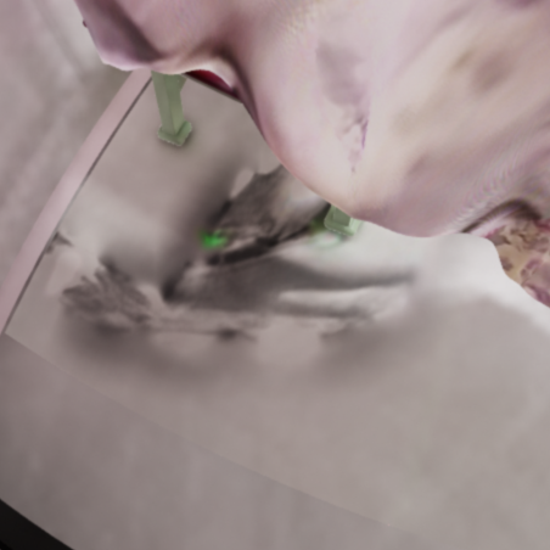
- So which is further, the spot at pixel x=453, y=4 or the spot at pixel x=220, y=421?
[a] the spot at pixel x=453, y=4
[b] the spot at pixel x=220, y=421
- b
- So which is further, the spot at pixel x=100, y=111 or the spot at pixel x=267, y=15?
[a] the spot at pixel x=100, y=111
[b] the spot at pixel x=267, y=15
- a
- Estimate how far from the lens the spot at pixel x=48, y=226 is.
[a] 585 centimeters
[b] 289 centimeters
[c] 143 centimeters
[d] 71 centimeters
- d
- In this picture, how far from the camera is the spot at pixel x=477, y=304?
[a] 109 centimeters
[b] 62 centimeters
- b
- How far is the spot at pixel x=73, y=342 from where the picture was taken?
[a] 67 centimeters
[b] 40 centimeters
[c] 184 centimeters
[d] 111 centimeters
- a
- Could you work out the distance between the spot at pixel x=220, y=421 and the spot at pixel x=73, y=342?
[a] 11 centimeters
[b] 21 centimeters
- b
